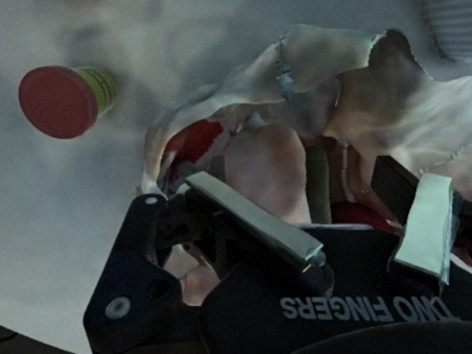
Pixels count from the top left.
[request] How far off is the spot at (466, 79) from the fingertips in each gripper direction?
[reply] 9.1cm to the right, 4.8cm up, 0.7cm forward.
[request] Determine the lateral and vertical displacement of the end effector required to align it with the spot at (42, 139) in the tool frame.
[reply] 22.0cm to the left, 2.0cm down.
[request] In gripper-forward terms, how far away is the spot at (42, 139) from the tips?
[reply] About 7.6cm.
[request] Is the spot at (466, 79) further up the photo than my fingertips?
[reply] Yes.
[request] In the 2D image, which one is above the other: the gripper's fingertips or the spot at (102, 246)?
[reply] The gripper's fingertips.
